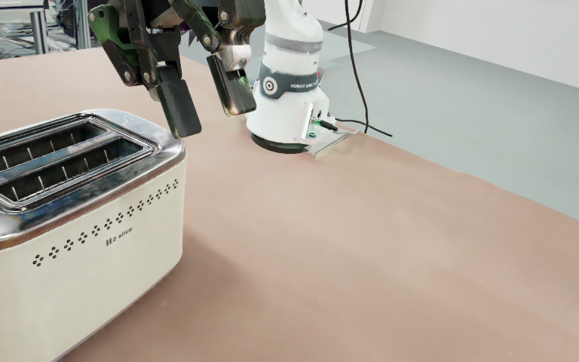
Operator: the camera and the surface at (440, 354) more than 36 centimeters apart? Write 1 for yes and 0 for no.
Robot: 1
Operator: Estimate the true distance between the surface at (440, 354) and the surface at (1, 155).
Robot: 52.4 centimeters
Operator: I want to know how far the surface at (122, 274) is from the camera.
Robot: 45.0 centimeters
